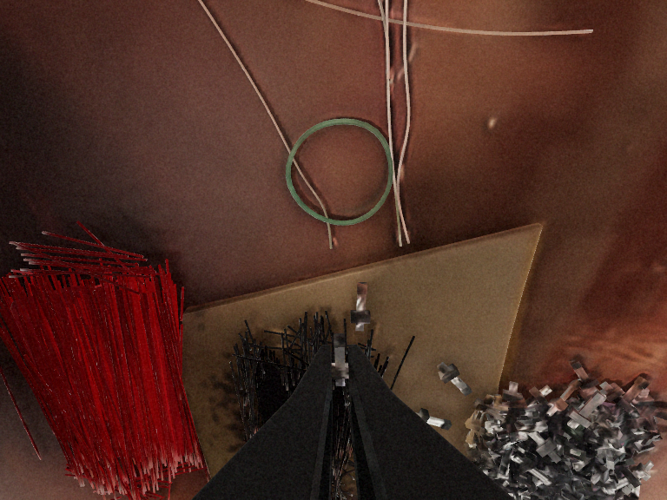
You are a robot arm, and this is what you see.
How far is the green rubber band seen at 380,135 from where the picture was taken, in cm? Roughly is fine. The green rubber band seen at 380,135 has a depth from the camera of 10 cm.
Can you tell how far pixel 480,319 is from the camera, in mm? Pixel 480,319 has a depth from the camera of 131 mm.
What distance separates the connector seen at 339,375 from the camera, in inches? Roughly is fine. The camera sees the connector seen at 339,375 at a depth of 4 in.
